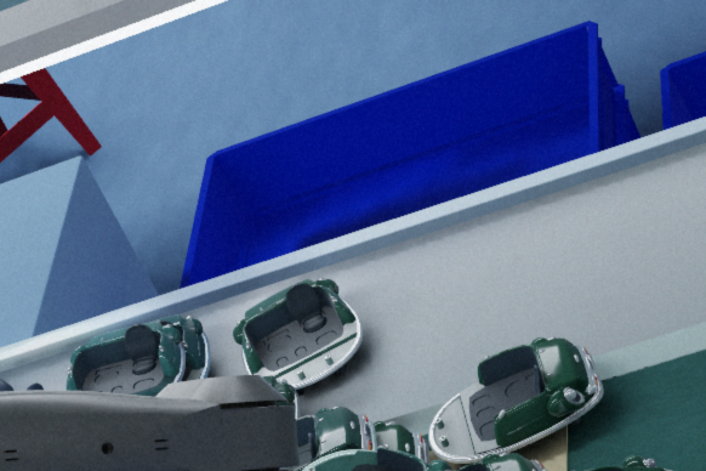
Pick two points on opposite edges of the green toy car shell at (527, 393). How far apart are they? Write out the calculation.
Physical span ~ 19.5 cm
Edge pixels: (429, 428), (596, 369)
Apparent span = sqrt((596 - 429)**2 + (428 - 369)**2) = 177 px
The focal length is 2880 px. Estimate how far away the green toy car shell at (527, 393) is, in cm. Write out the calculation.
Depth = focal length * physical span / apparent span = 2880 * 19.5 / 177 = 317.3 cm
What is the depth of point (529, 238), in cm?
344.2
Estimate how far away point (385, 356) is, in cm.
336.7
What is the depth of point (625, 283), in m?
3.270
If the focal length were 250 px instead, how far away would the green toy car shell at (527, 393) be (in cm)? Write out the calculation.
Depth = focal length * physical span / apparent span = 250 * 19.5 / 177 = 27.5 cm
